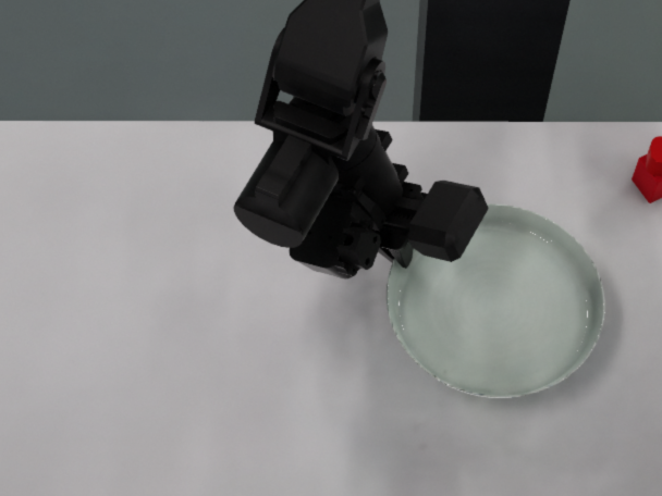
Tell me the distance from the camera to the red block at pixel (659,176). Measure in mm.
1162
Report the depth value at the green plate at pixel (514,289). Measure in mm.
1107
From pixel (640,332), how far is the green plate at pixel (514,289) (mm)?
121
More than 500 millimetres between the camera and pixel (506,201)?
Yes.
